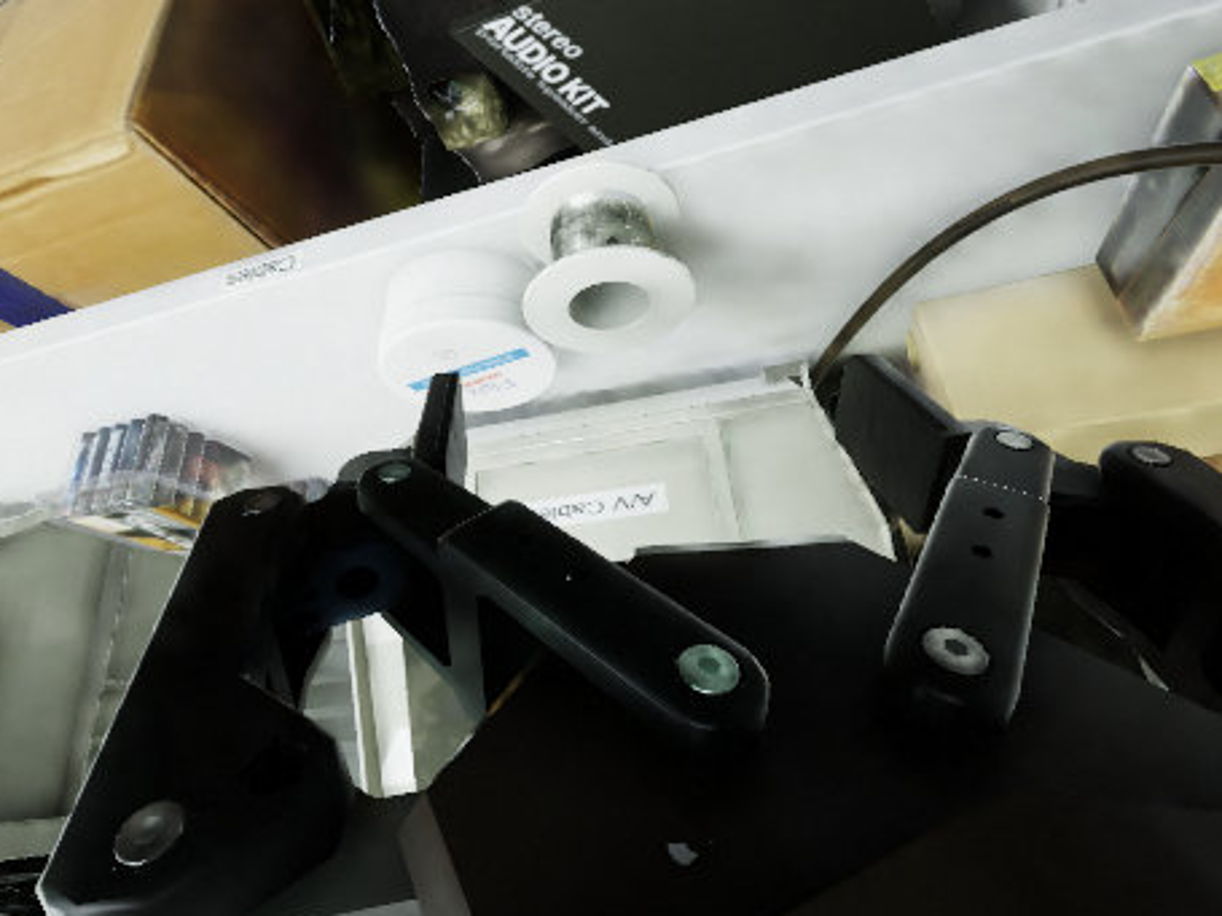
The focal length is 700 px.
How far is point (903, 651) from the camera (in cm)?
6.9
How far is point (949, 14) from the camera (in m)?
0.43
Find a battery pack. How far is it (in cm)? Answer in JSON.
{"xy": [183, 474], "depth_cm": 32.9}
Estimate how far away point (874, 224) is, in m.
0.24
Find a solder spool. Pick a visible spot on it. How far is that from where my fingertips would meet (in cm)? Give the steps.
Where the fingertips would meet: at (645, 377), depth ≈ 16.6 cm
Solder spool: at (576, 216), depth ≈ 21.2 cm
Ahead = object depth - fingertip depth = 21.2 - 16.6 = 4.6 cm
Right of the fingertips ≈ -1.5 cm
Down from the fingertips ≈ -5.0 cm
Total distance = sqrt(ahead^2 + right^2 + down^2) = sqrt(4.6^2 + (-1.5)^2 + (-5.0)^2) = 7.0 cm
